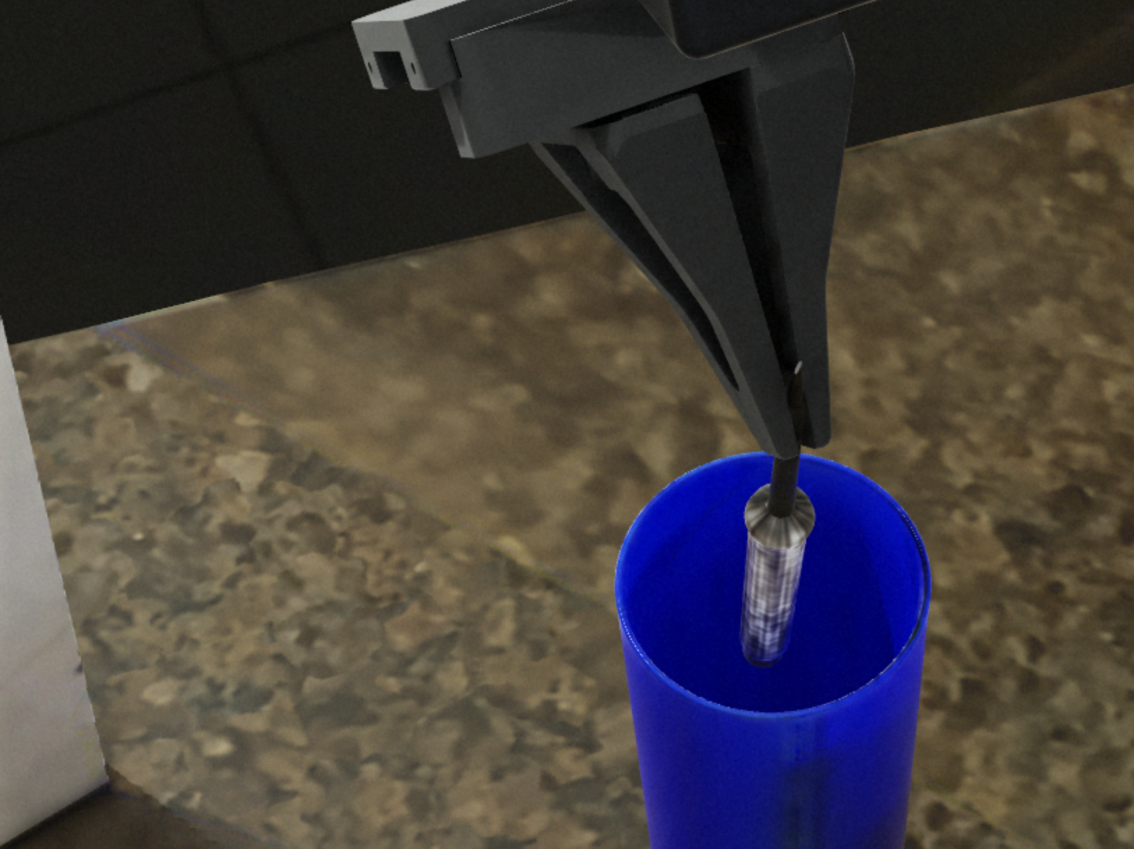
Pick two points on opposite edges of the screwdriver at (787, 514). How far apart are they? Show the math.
Physical size ≈ 1.4 cm
Endpoints: (744, 512), (814, 516)
Size in the image = √((814 - 744)² + (516 - 512)²) = 70 px
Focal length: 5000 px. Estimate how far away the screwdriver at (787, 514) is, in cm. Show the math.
Distance from the camera = focal length × physical size / size in the image = 5000 × 1.4 / 70 = 100.0 cm
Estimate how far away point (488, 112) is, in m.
0.889
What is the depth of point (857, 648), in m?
1.079
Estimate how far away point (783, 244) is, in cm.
91.5
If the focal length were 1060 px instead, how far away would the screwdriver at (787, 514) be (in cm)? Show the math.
Distance from the camera = focal length × physical size / size in the image = 1060 × 1.4 / 70 = 21.2 cm
